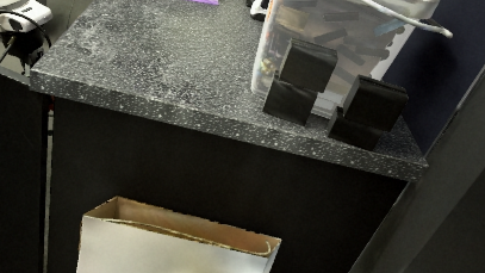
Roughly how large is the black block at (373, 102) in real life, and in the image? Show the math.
True span ≈ 7.6 cm
Edge pixels: (348, 94), (401, 111)
Span in pixels = sqrt((401 - 348)^2 + (111 - 94)^2) = 56 px
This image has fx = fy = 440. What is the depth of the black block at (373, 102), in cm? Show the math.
Distance from the camera = focal length * true span / span in pixels = 440 * 7.6 / 56 = 59.7 cm
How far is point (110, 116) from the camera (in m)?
0.698
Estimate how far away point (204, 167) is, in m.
0.734
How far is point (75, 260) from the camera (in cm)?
90.4
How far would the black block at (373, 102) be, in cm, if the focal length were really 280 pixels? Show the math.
Distance from the camera = focal length * true span / span in pixels = 280 * 7.6 / 56 = 38.0 cm
